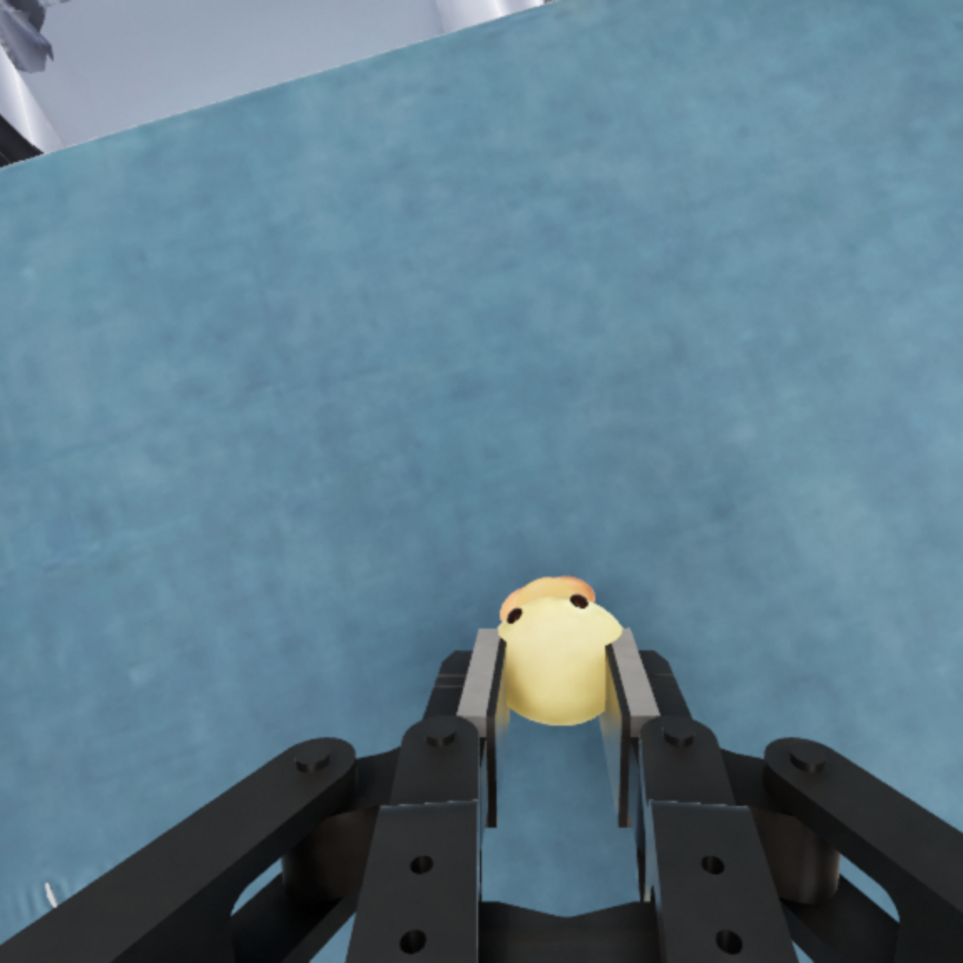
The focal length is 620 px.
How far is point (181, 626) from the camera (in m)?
0.189
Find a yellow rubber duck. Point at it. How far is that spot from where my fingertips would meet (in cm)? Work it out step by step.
Where the fingertips would meet: pixel (554, 682), depth ≈ 13.7 cm
Yellow rubber duck: pixel (557, 666), depth ≈ 12.7 cm
Ahead = object depth − fingertip depth = 12.7 − 13.7 = -1.0 cm
Right of the fingertips ≈ 0.0 cm
Down from the fingertips ≈ -0.7 cm
Distance = √(ahead² + right² + down²) = √((-1.0)² + 0.0² + (-0.7)²) = 1.2 cm
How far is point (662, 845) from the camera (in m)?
0.070
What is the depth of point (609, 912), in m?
0.070
